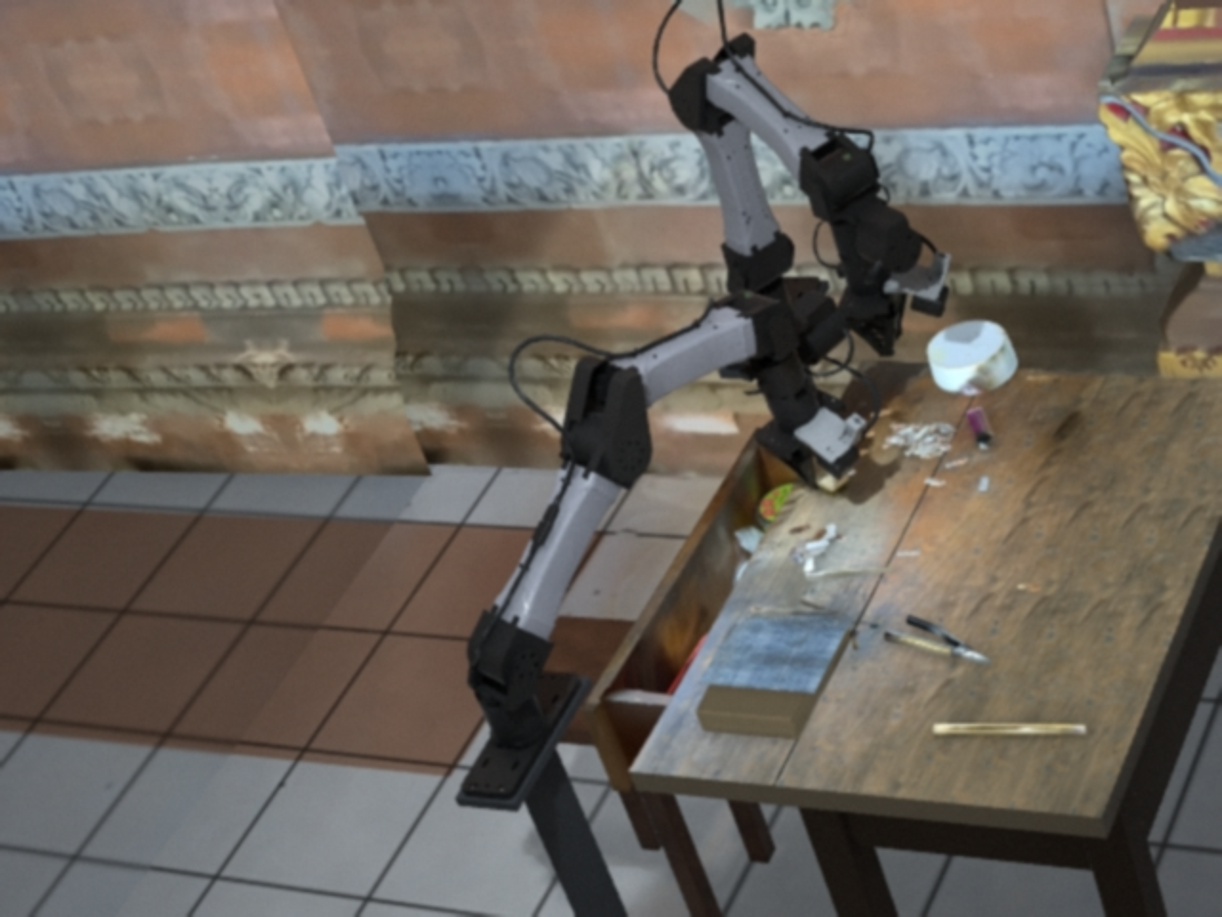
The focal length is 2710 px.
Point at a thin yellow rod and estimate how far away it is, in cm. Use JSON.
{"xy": [1049, 726], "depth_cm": 287.7}
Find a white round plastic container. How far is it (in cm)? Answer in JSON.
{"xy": [991, 360], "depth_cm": 338.8}
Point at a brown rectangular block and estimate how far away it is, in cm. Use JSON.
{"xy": [781, 719], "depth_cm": 298.2}
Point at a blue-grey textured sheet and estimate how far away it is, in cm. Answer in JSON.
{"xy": [755, 658], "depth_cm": 306.8}
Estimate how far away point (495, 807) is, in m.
3.068
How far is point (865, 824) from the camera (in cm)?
307.8
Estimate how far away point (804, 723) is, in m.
3.004
